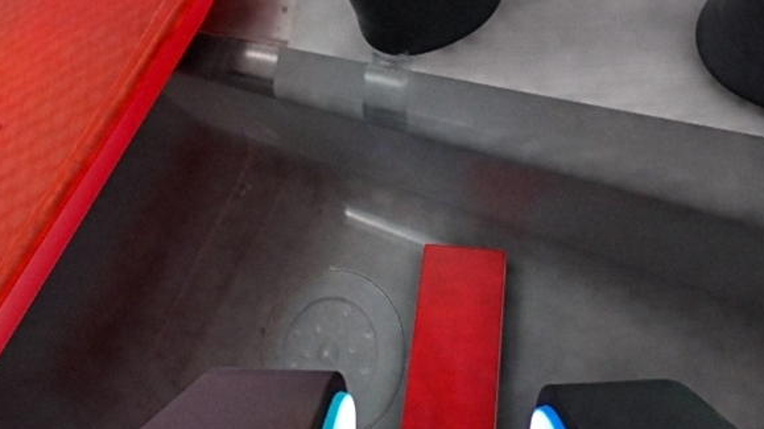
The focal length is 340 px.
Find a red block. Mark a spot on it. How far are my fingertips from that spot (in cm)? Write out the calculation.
Where the fingertips would meet: at (439, 398), depth ≈ 8.0 cm
Red block: at (455, 277), depth ≈ 11.8 cm
Ahead = object depth - fingertip depth = 11.8 - 8.0 = 3.8 cm
Right of the fingertips ≈ 0.8 cm
Down from the fingertips ≈ -1.9 cm
Distance = sqrt(ahead^2 + right^2 + down^2) = sqrt(3.8^2 + 0.8^2 + (-1.9)^2) = 4.3 cm
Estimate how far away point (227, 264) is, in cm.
16.4
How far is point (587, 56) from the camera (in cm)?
8.1
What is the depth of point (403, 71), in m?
0.090
